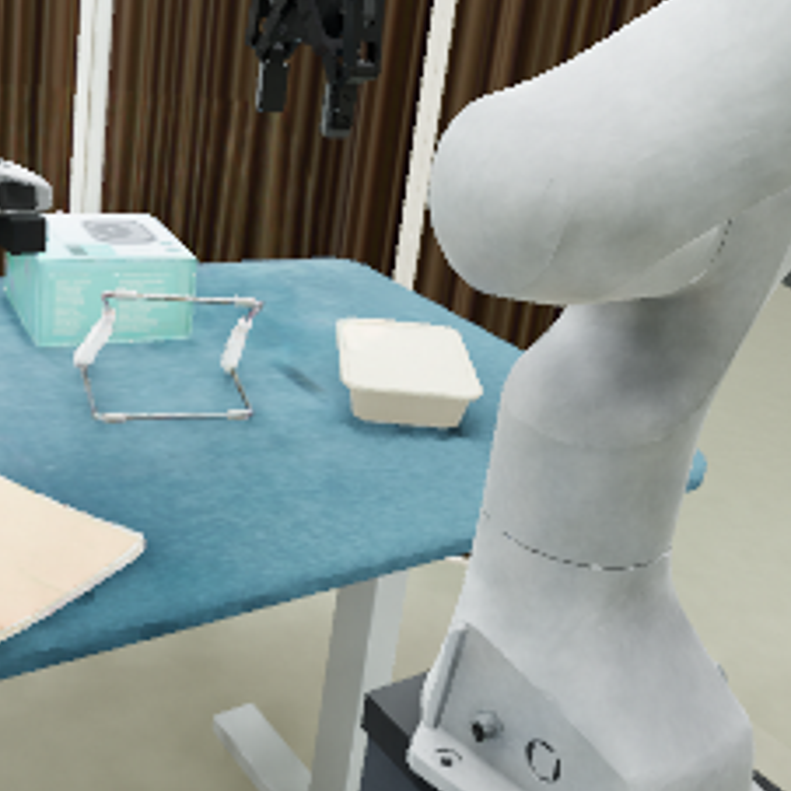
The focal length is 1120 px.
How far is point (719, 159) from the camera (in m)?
0.484
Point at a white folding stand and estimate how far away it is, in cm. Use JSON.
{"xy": [236, 414], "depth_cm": 106.7}
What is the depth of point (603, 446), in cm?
57.5
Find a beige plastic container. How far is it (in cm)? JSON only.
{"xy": [383, 404], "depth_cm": 109.9}
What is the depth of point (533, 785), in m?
0.606
